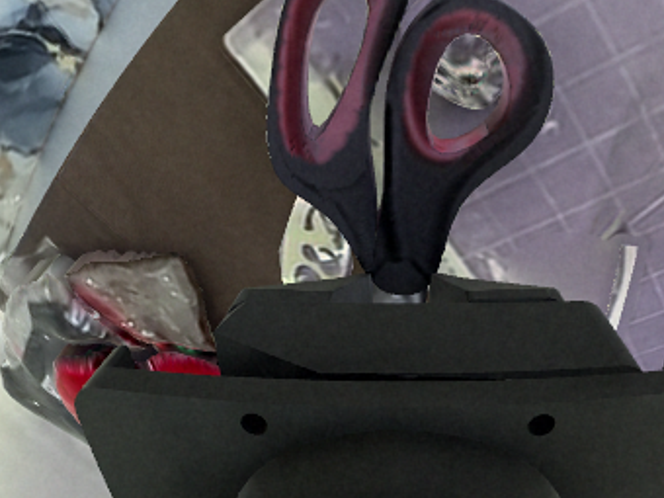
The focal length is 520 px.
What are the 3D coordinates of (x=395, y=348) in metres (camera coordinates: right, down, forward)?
(0.010, 0.016, 0.084)

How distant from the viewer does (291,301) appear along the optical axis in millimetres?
94

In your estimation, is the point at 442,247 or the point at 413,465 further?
the point at 442,247

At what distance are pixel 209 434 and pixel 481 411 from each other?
39 millimetres

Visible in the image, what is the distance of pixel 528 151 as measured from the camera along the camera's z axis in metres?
0.188

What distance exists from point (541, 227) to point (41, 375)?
0.363m

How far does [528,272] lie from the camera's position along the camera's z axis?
22.4cm

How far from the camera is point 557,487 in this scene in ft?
0.228

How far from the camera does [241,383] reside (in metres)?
0.073

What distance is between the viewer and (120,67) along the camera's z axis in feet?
2.224

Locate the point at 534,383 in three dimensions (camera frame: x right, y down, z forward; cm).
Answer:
(2.8, 1.9, 6.8)

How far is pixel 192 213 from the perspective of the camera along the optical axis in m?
0.267

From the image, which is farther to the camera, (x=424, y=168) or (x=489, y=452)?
(x=424, y=168)

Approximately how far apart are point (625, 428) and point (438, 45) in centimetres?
9.3

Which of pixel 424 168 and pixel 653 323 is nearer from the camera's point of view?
pixel 424 168

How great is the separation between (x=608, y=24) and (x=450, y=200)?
0.284ft

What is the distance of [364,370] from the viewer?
8.0 centimetres

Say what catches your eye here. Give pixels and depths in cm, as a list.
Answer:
- clear bag [118,286]: 30.1 cm
